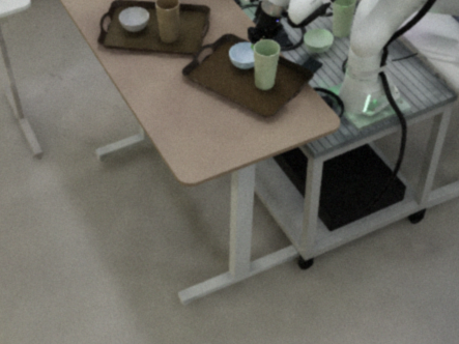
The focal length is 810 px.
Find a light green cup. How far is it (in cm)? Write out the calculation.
Location: (263, 61)
Endpoints: (266, 39), (266, 90)
Apparent span = 90 - 39 = 51 px
Physical span ~ 17.5 cm
Distance = focal length * physical span / apparent span = 810 * 17.5 / 51 = 277.9 cm
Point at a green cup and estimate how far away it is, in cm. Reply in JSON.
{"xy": [341, 30], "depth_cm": 316.5}
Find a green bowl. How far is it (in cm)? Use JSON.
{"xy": [312, 40], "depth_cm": 318.1}
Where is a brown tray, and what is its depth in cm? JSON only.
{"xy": [266, 102], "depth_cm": 277.6}
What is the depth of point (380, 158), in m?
3.60
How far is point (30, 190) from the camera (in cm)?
380.7
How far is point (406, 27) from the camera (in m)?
2.55
